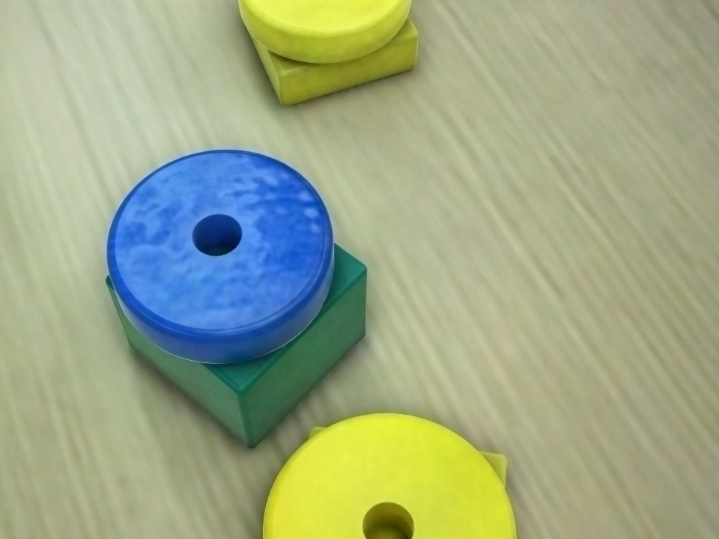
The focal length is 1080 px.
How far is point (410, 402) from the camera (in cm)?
19.7
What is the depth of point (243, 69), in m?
0.24
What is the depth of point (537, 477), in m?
0.19
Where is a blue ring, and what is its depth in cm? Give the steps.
Location: (188, 324)
Endpoints: (106, 256), (333, 256)
Span in pixels = 333 - 106 = 227 px
True span ≈ 3.7 cm
Distance from the camera = focal length * true span / span in pixels = 1080 * 3.7 / 227 = 17.6 cm
